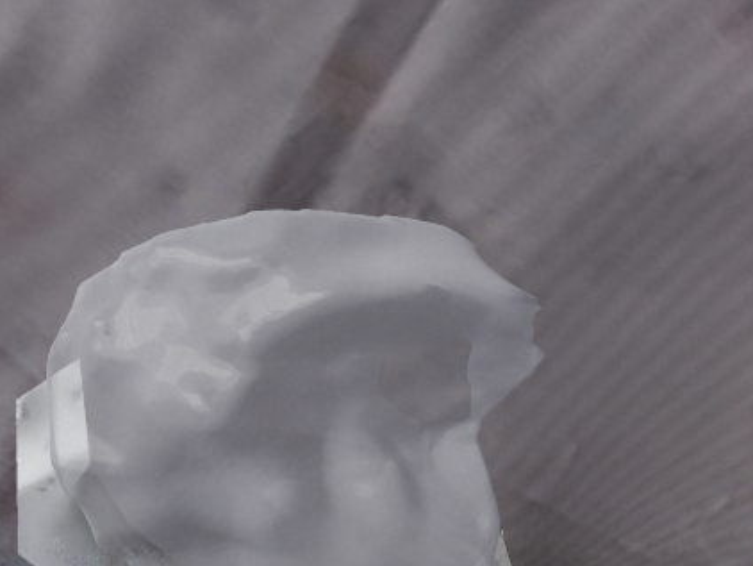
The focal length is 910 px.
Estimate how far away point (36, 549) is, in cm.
11.9
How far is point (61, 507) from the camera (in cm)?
12.0
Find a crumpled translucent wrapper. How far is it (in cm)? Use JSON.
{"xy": [318, 390], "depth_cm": 12.2}
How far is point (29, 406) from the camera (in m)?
0.124
